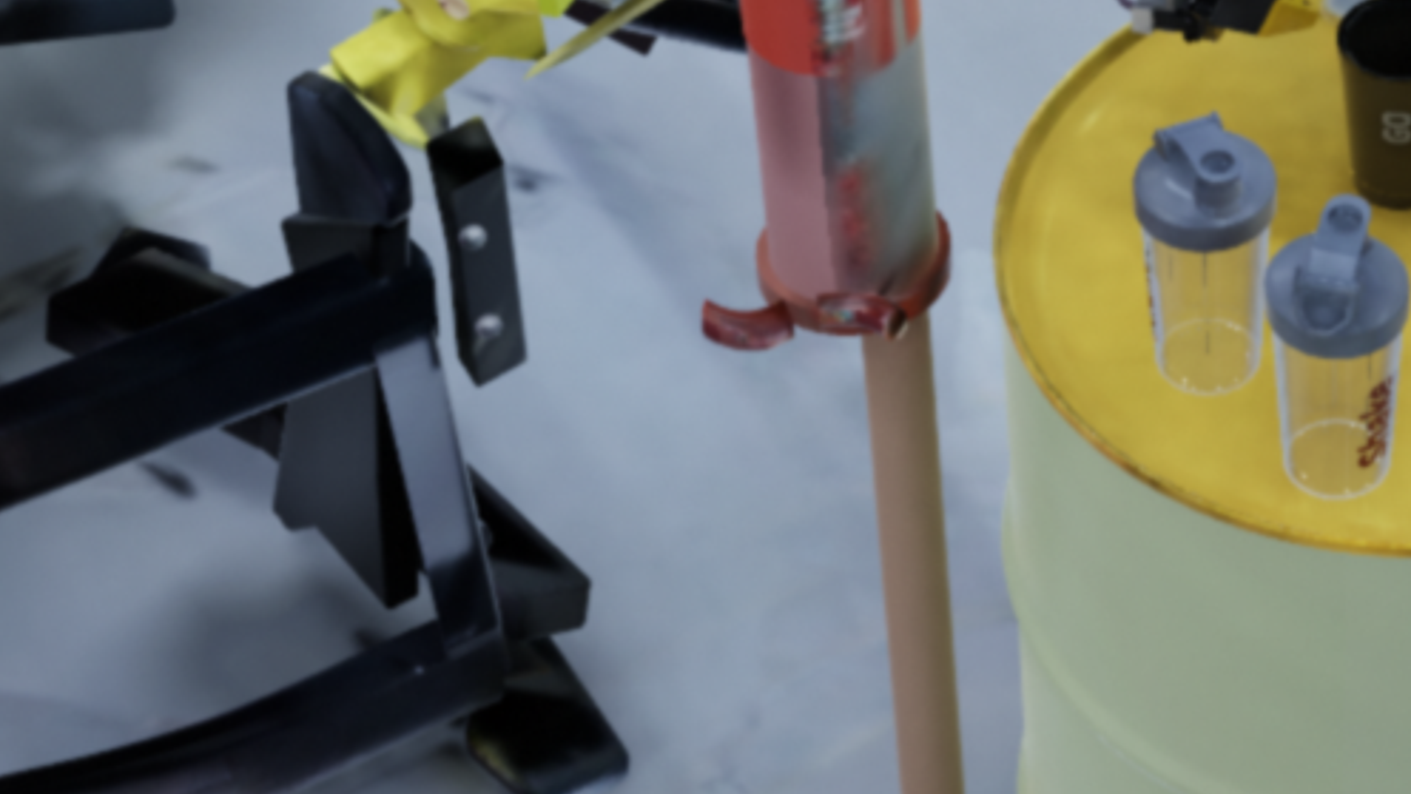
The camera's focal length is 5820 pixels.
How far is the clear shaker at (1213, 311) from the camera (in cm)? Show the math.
Actual size ~ 7.4 cm
Edges: (1149, 311), (1263, 311)
Size in the image = 1263 - 1149 = 114 px
Distance = focal length * actual size / size in the image = 5820 * 7.4 / 114 = 377.8 cm
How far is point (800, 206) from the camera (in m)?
4.005
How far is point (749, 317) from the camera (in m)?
4.034
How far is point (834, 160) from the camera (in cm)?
396.3
